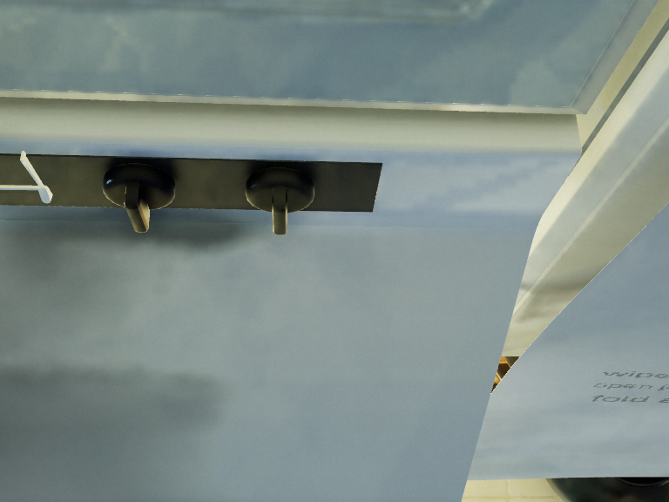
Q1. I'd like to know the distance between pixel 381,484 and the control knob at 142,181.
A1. 173 mm.

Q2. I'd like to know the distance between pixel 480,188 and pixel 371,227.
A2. 56 mm.

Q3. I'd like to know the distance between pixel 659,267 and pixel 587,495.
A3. 650 mm.

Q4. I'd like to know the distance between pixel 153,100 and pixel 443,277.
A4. 155 mm.

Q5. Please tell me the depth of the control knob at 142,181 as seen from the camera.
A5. 316 mm.

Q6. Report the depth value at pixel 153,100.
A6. 310 mm.

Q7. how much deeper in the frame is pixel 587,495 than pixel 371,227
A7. 561 mm.

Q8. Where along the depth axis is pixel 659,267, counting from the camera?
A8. 366 mm.

